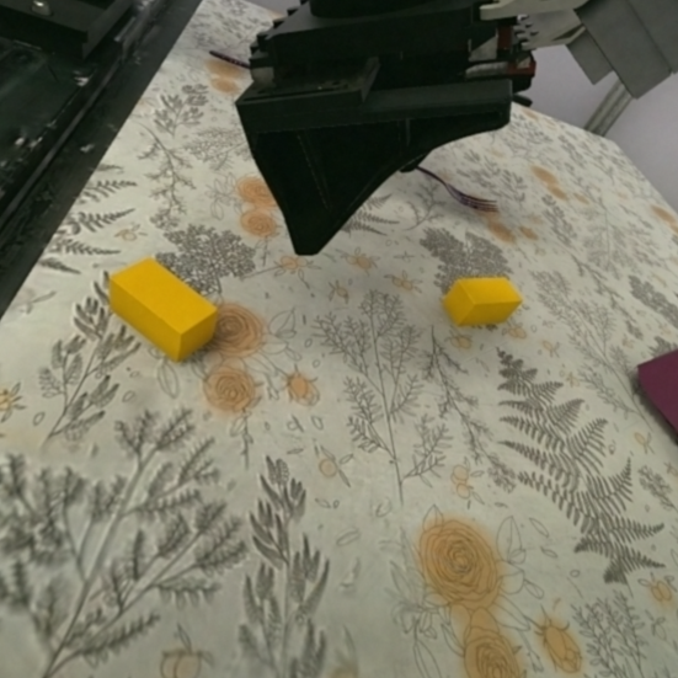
Which is the closer of the two, the surface at 12,354 or the surface at 459,452?
Answer:
The surface at 12,354
Work out how far the dark purple fork located at 453,192 is from the camera's viewpoint. (in inches) A rough figure will do. Spell it out.
Answer:
Seventeen inches
So how far away from us is the yellow block located at 139,303 in this picture, in inches? A rough figure will do. Spell it out.
Answer:
Nine inches
I'm wondering how far the dark purple fork located at 453,192 is from the yellow block located at 139,303. (in inches) A rough figure will do. Spell it out.
Answer:
Twelve inches
Give me the depth of the surface at 519,495. (in inches) A rough figure will do. Spell it out.
Answer:
Ten inches
